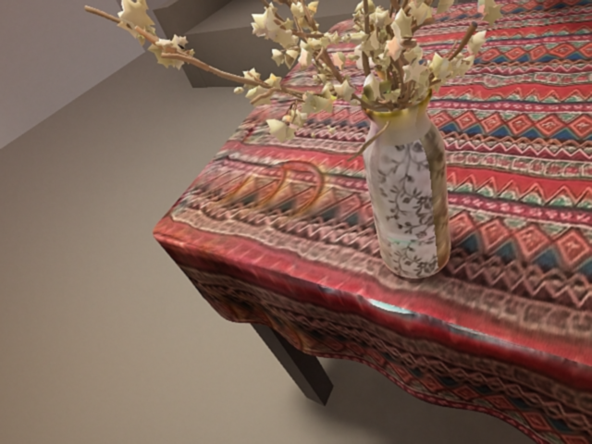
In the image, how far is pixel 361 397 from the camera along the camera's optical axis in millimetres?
1012

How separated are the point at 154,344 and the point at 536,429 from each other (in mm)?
1263

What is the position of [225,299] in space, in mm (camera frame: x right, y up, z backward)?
(-114, -124, -585)

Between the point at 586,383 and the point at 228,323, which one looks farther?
the point at 228,323

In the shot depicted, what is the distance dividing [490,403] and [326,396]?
2.244 feet

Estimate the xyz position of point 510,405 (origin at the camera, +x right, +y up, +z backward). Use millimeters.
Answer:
(228, -195, -388)

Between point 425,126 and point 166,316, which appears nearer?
point 425,126

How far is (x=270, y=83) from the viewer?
20.6cm

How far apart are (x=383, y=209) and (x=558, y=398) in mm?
230

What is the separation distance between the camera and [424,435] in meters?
0.908

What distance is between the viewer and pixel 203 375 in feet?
3.943

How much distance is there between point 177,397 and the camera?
117.5 cm

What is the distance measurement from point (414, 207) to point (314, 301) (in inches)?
7.38

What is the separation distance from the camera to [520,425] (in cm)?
40.4

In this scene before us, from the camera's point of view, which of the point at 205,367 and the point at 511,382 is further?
the point at 205,367

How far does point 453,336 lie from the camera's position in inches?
13.38

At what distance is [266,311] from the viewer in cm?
54.3
